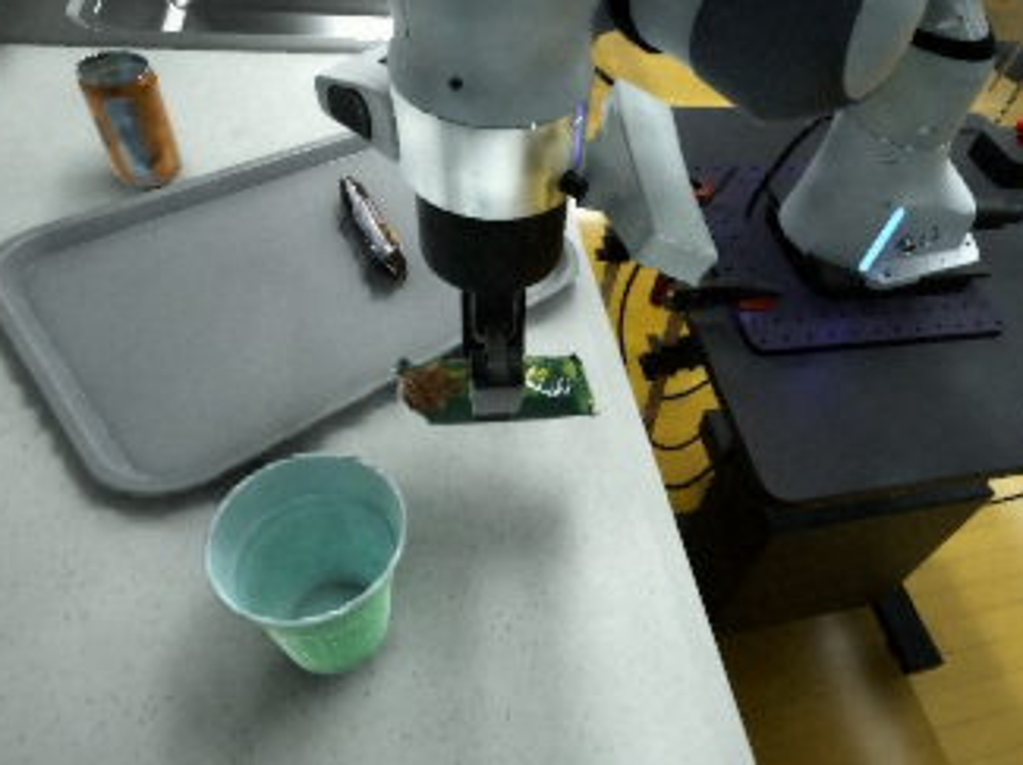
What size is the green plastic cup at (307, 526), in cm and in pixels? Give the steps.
Physical size ≈ 10.0 cm
Edge pixels: (280, 648), (324, 453)
Size in the image = √((324 − 280)² + (648 − 453)²) = 200 px
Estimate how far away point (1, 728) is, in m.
0.379
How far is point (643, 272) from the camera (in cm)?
198.4
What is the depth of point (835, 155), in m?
0.704
